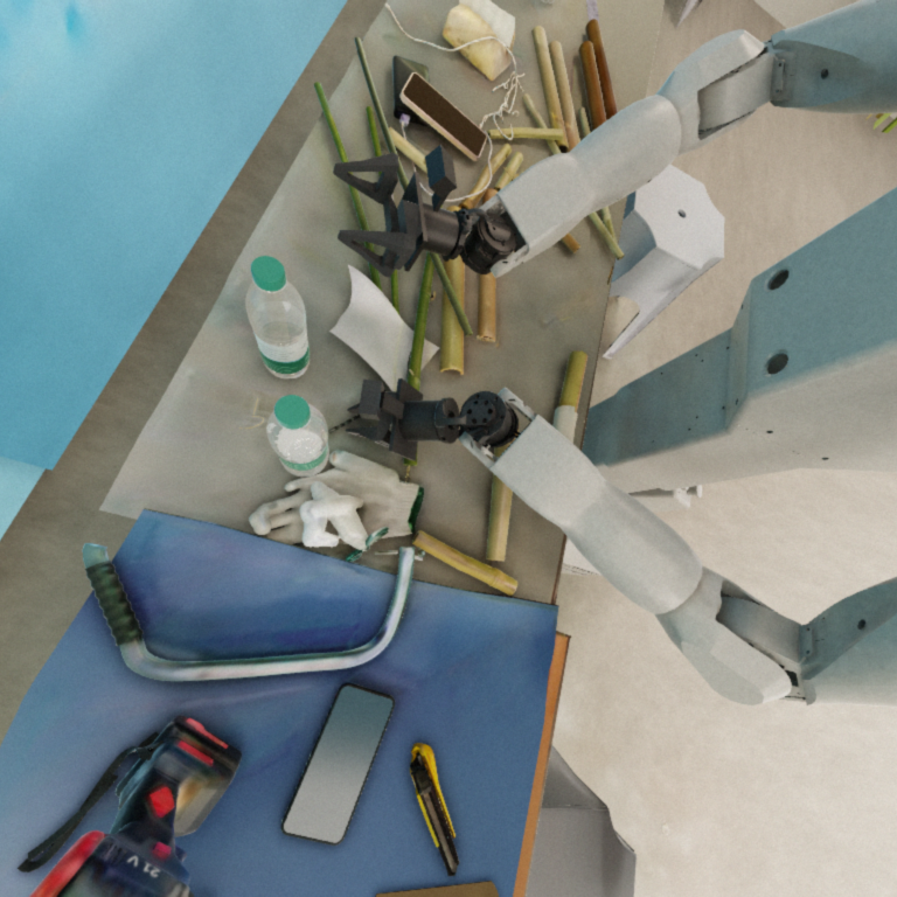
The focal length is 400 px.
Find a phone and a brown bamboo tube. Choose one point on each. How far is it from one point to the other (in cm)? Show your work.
Phone: at (327, 795), depth ≈ 48.2 cm
Brown bamboo tube: at (607, 96), depth ≈ 94.8 cm
Gap across the image ≈ 133.9 cm
Depth gap = 94.8 - 48.2 = 46.6 cm
Distance = √(gap across the image² + depth gap²) = √(133.9² + 46.6²) = 141.8 cm
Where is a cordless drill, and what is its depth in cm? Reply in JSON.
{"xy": [148, 868], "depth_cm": 29.0}
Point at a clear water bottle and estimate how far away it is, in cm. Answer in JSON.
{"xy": [271, 311], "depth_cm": 42.9}
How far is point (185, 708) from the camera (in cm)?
46.3
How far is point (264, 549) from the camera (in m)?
0.518
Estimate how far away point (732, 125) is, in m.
0.607
